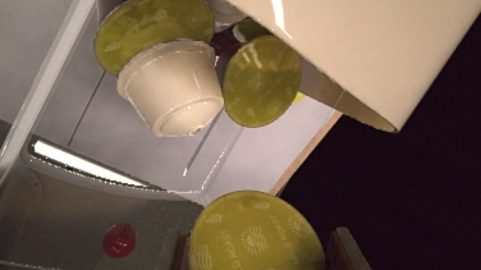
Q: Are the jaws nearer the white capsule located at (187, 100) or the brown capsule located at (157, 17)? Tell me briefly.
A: The nearer one: the white capsule.
